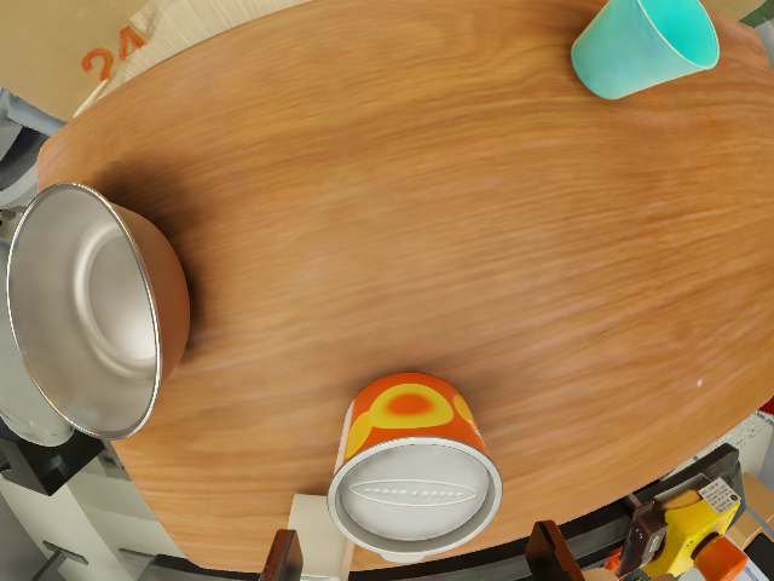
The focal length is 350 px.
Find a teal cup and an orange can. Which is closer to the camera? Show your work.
Teal cup: at (675, 30), depth ≈ 8.8 cm
Orange can: at (429, 403), depth ≈ 13.1 cm
Comparison: 8.8 < 13.1
Closer: teal cup
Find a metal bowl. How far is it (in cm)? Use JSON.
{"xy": [93, 334], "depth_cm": 15.8}
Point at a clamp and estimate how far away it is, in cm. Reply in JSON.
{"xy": [642, 542], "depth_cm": 15.5}
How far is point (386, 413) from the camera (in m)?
0.127
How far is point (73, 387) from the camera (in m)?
0.131
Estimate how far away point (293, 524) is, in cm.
15.1
